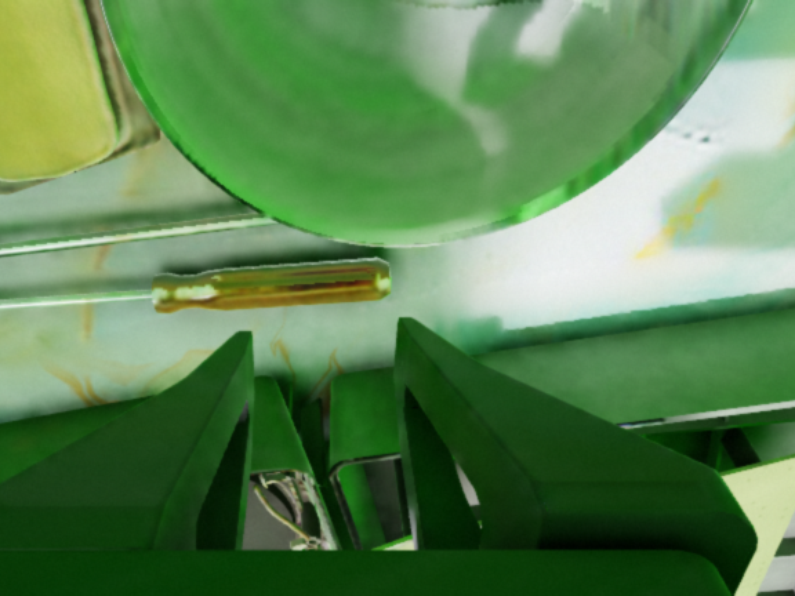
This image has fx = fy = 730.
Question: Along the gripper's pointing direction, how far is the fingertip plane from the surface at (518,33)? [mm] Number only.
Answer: 81

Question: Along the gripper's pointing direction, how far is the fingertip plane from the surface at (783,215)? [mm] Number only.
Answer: 93

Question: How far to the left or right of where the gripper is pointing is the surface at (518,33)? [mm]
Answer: 52 to the right

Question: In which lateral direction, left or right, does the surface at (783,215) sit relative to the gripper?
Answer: right

